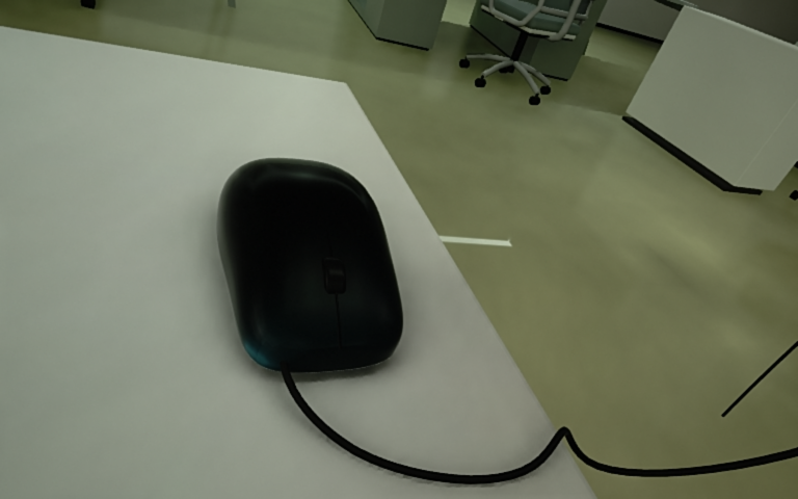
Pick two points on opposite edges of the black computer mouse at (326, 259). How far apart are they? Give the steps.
Real span ≈ 5.8 cm
Edge pixels: (225, 283), (388, 245)
Span in pixels = √((388 - 225)² + (283 - 245)²) = 167 px
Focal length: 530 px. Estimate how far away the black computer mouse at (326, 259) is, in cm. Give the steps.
Depth = focal length · real span / span in pixels = 530 · 5.8 / 167 = 18.4 cm
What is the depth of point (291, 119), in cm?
32.4
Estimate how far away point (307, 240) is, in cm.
17.6
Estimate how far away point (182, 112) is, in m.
0.291
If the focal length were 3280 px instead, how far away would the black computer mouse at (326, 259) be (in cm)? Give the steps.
Depth = focal length · real span / span in pixels = 3280 · 5.8 / 167 = 113.9 cm
